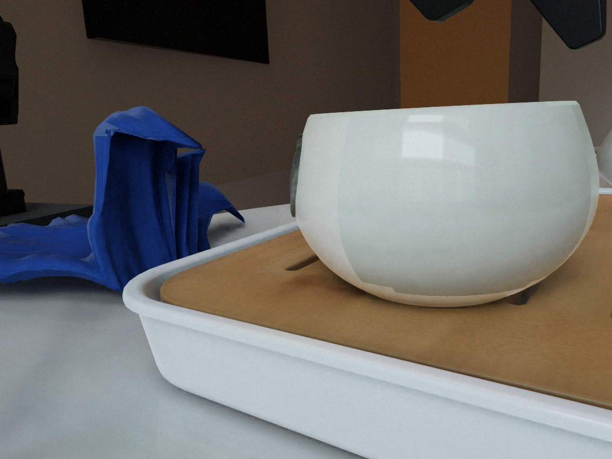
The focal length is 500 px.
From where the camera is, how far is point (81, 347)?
0.15 meters

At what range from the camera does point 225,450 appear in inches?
3.91

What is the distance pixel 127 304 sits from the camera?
0.12 meters

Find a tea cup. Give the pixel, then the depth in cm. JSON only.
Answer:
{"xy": [476, 215], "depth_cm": 8.4}

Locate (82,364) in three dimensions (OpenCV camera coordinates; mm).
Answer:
(-62, 37, 139)

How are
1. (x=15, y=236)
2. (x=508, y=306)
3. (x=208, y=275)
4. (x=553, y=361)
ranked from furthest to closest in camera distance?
(x=15, y=236)
(x=208, y=275)
(x=508, y=306)
(x=553, y=361)

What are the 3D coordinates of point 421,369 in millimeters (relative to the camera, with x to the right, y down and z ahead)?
(18, 21, 76)

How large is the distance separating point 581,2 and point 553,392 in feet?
0.50

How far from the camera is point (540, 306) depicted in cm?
10.1

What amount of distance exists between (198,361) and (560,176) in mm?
81

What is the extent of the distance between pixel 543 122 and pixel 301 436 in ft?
0.25

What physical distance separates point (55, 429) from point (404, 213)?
8.8 centimetres

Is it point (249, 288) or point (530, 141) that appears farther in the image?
point (249, 288)

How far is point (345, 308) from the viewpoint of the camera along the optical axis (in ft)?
0.35

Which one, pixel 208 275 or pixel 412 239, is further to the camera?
pixel 208 275

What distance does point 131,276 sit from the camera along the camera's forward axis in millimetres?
179

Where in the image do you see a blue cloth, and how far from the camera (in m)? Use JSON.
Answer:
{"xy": [131, 173], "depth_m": 0.186}

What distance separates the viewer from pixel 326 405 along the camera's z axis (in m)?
0.09

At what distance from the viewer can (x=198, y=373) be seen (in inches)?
4.38
